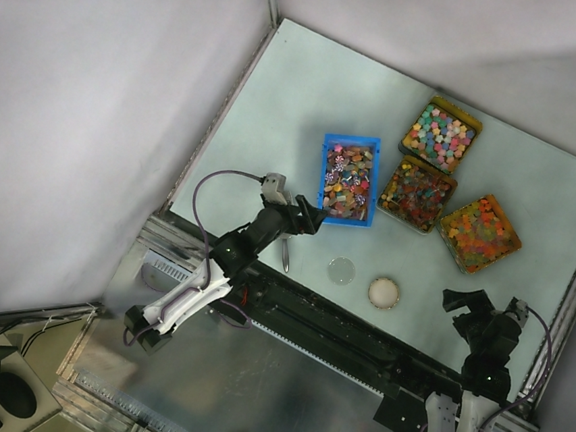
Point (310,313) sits 1.3 meters from the camera.
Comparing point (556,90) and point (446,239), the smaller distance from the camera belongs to point (556,90).
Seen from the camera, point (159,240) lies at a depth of 1.3 meters.
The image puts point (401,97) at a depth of 1.3 meters.
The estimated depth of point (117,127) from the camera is 0.9 meters.
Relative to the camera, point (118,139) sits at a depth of 1.0 meters.
